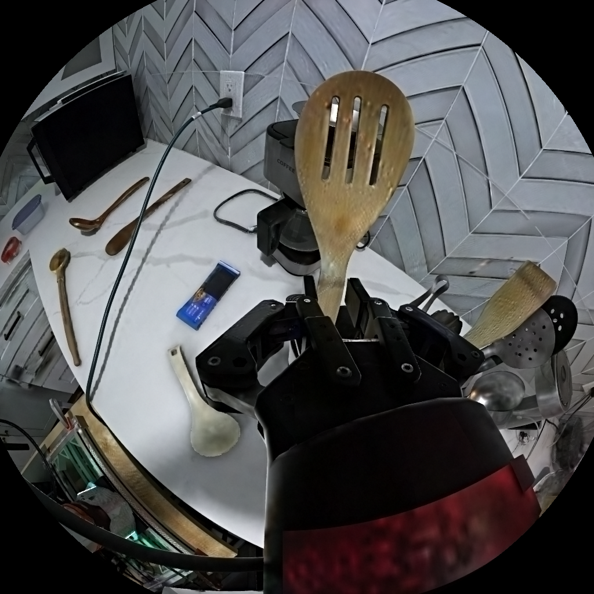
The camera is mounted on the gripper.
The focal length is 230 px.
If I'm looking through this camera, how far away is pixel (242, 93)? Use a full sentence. From where the picture was taken, pixel (242, 93) is about 345 mm away.
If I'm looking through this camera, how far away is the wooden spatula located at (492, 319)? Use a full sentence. From where the picture was taken, the wooden spatula located at (492, 319) is about 175 mm away.
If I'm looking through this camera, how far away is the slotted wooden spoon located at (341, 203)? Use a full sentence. From where the picture was taken, the slotted wooden spoon located at (341, 203) is about 121 mm away.
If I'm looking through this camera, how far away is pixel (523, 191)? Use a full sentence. From where the picture was taken, pixel (523, 191) is about 199 mm away.
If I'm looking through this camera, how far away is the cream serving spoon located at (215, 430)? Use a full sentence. From where the picture was taken, the cream serving spoon located at (215, 430) is about 291 mm away.
